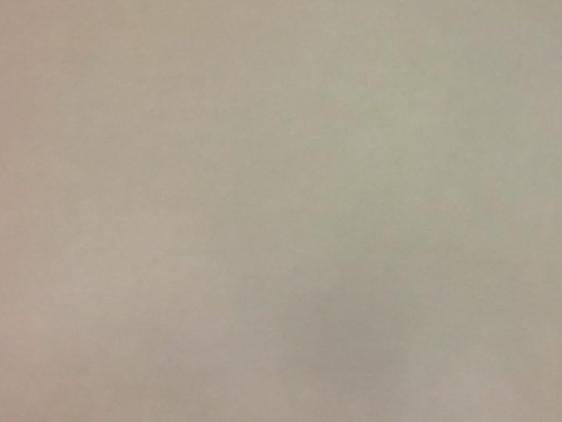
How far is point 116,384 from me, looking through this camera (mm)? 225
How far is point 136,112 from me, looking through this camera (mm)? 224
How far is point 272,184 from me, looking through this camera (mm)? 226
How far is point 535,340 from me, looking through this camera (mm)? 230
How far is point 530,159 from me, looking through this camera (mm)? 230
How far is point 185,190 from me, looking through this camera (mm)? 225
